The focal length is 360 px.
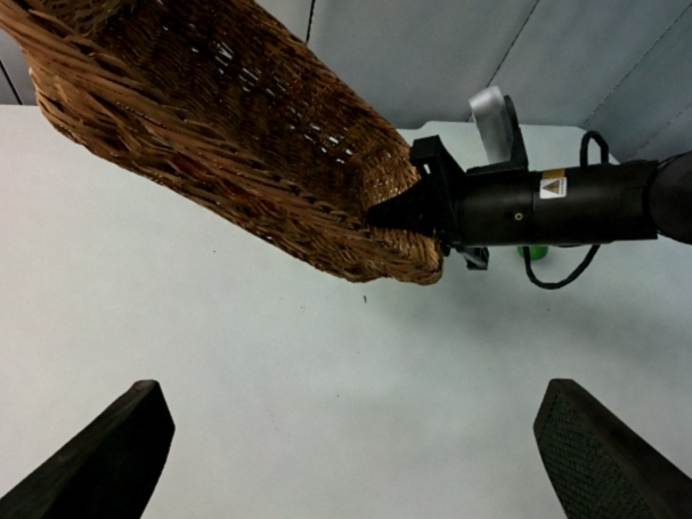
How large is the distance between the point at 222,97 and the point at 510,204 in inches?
9.16

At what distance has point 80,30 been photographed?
20.5 cm

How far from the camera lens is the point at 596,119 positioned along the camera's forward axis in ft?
3.17

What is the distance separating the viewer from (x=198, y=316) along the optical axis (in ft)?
1.25

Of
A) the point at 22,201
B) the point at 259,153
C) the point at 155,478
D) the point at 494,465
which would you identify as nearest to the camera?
the point at 155,478

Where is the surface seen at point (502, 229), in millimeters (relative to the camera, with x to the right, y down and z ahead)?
(117, -22, 265)

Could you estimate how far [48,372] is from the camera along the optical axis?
318 millimetres

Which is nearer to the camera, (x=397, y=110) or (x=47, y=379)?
(x=47, y=379)

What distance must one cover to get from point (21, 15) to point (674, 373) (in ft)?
2.44

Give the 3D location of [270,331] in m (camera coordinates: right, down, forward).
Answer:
(-0.082, 0.078, 0.391)

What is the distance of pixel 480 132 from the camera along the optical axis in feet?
0.99

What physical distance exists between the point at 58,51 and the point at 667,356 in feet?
2.42

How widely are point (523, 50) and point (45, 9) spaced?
797mm

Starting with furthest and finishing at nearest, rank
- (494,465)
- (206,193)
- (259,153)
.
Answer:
(494,465) > (259,153) > (206,193)

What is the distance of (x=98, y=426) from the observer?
77 millimetres

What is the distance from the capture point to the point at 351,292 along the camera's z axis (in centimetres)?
44.7

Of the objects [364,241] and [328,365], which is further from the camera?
[328,365]

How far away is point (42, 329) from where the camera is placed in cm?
33.6

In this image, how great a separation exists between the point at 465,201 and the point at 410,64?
0.48 m

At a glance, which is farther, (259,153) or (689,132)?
(689,132)

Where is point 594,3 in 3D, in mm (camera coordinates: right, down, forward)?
(465, -478, 659)

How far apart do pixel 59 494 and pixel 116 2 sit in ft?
0.94

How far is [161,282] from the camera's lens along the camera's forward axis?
391 millimetres
